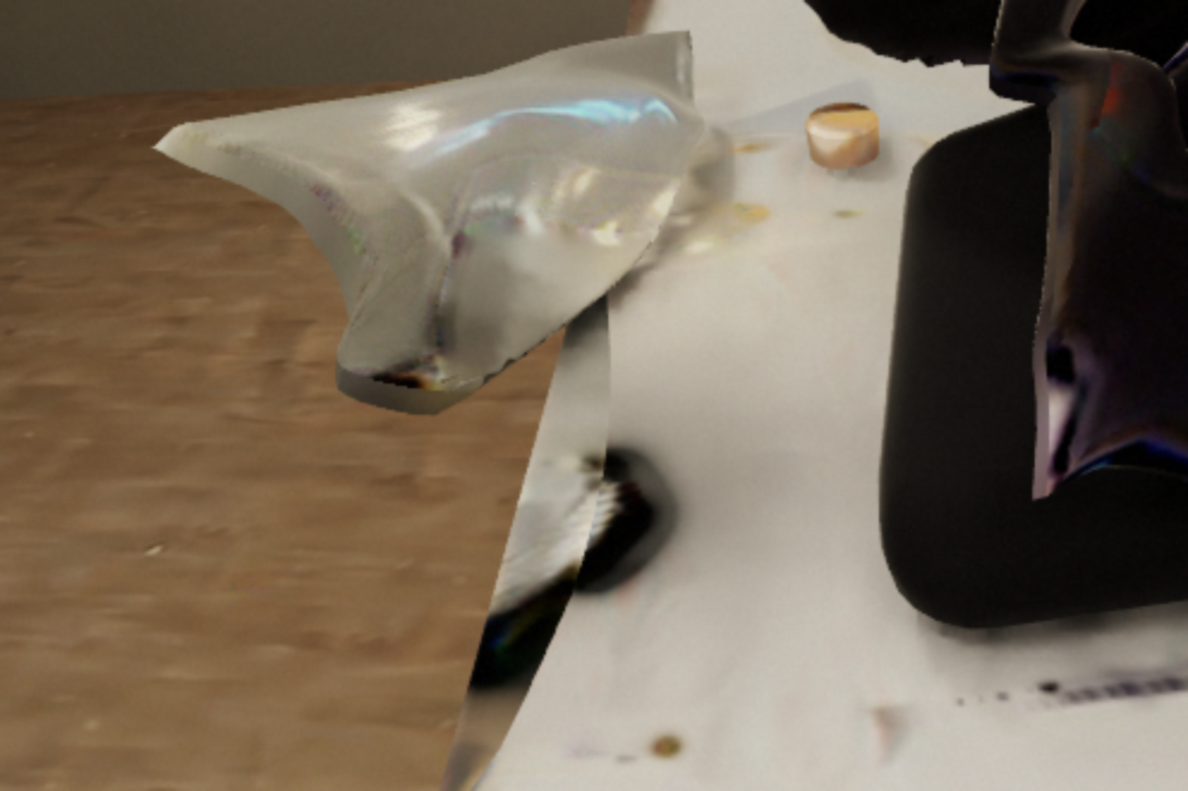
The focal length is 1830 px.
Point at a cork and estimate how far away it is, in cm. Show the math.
Position in the image: (829, 142)
Endpoints: (807, 136), (878, 136)
Size in pixels = 878 - 807 = 71 px
Physical size ≈ 1.6 cm
Depth = focal length * physical size / size in pixels = 1830 * 1.6 / 71 = 41.2 cm
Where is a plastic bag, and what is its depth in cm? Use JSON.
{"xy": [463, 231], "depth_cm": 38.1}
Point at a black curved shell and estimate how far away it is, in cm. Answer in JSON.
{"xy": [1098, 339], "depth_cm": 24.5}
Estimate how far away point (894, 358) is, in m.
0.317
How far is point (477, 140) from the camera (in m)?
0.393
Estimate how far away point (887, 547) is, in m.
0.285
